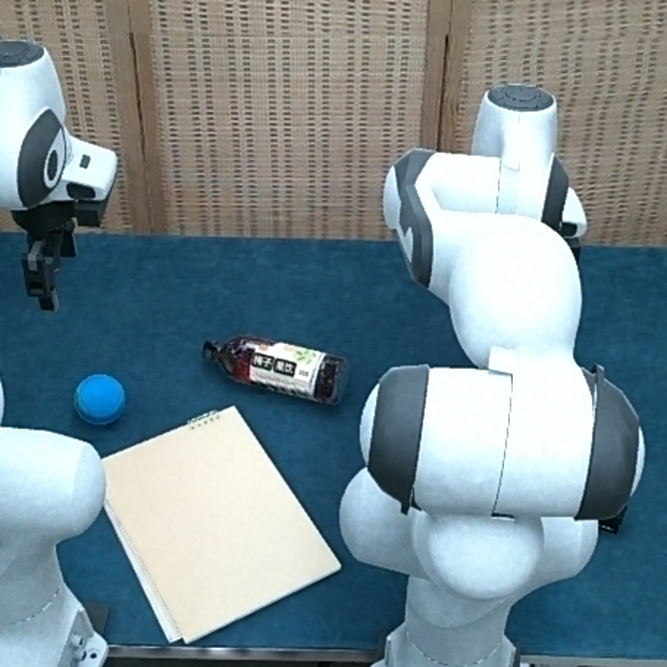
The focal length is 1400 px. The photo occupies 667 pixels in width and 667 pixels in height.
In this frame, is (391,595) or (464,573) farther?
(391,595)

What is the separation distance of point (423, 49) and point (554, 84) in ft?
0.78

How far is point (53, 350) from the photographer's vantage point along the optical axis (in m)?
2.00

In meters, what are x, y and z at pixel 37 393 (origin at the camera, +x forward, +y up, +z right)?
(1.949, -0.082, -0.410)

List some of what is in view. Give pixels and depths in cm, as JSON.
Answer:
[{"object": "blue ball", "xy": [99, 397], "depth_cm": 186.5}, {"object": "cream stationery", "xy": [196, 526], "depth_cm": 179.3}, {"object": "dark bottle", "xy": [316, 385], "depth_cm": 189.7}]

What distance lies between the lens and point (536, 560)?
112.8cm

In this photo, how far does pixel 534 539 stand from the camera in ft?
3.68

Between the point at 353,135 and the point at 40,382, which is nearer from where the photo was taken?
the point at 40,382

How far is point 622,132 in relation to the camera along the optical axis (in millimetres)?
2382

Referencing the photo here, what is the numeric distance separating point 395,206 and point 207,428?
0.62 meters

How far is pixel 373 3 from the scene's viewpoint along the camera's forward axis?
2145 mm

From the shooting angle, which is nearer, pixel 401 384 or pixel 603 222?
pixel 401 384

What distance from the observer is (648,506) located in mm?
1829

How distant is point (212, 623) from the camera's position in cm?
170.0

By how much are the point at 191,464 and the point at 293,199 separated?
728 mm

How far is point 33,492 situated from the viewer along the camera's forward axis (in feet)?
4.53

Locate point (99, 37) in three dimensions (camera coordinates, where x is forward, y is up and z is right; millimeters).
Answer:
(2212, 466, -369)

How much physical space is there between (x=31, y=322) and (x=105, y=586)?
0.47 m
